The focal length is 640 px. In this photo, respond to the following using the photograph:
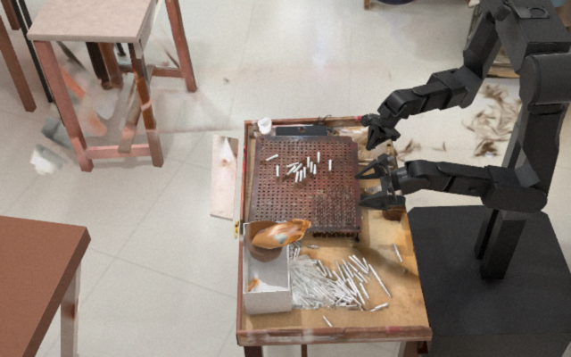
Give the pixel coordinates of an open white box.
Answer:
(266, 239)

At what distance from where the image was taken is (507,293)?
2.392 metres

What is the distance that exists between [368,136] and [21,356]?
115.0 cm

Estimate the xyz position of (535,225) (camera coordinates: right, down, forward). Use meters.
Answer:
(1.018, 0.191, 2.609)

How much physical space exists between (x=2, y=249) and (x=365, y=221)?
1067mm

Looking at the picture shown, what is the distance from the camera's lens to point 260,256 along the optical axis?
5.618 ft

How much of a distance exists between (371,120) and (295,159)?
276mm

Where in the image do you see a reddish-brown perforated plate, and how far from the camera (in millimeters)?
(343,202), 1878 millimeters

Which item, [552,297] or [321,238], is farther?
[552,297]

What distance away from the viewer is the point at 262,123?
2162 mm

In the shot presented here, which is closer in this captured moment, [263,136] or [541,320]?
[263,136]

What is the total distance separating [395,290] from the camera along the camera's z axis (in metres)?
1.742

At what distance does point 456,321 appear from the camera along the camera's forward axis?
2314 mm

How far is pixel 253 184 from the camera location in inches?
76.87

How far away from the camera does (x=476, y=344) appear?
2.328m

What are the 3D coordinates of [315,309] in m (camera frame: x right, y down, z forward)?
(0.080, 0.348, 1.707)

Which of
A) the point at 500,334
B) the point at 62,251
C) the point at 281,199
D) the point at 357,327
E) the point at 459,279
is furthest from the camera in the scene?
the point at 459,279

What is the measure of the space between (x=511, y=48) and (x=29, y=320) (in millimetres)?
1467

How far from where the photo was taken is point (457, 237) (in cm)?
257.5
